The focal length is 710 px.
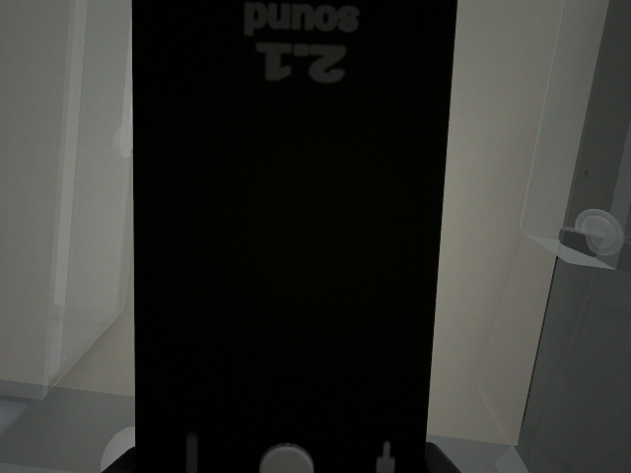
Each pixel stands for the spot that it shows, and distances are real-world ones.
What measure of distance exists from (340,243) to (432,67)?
2.5 centimetres

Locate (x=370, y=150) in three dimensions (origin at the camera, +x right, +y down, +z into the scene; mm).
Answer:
(7, -11, 89)

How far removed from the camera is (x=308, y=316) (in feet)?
0.30

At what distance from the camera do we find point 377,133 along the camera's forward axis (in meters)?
0.09

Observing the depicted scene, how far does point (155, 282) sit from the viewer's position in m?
0.09

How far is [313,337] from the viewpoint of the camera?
0.09 metres

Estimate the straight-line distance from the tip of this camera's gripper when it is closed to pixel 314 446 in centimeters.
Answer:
1.7

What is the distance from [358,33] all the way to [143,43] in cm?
2.6

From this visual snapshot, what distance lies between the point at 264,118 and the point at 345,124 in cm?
1.0

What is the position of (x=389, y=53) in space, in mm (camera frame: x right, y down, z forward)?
(9, -22, 87)

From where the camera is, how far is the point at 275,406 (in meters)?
0.10

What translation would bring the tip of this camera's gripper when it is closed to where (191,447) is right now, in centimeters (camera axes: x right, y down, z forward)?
(-1.2, -0.8, -1.4)

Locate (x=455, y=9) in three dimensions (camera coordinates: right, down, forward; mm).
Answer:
(17, -28, 87)

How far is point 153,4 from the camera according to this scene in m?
0.09

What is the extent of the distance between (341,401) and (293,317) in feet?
0.04

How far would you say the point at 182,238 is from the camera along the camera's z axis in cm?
9.1

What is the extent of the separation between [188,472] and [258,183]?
1.61 inches

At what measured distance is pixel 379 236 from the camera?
0.09 metres

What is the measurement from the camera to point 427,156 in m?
0.09

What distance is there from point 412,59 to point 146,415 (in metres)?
0.06
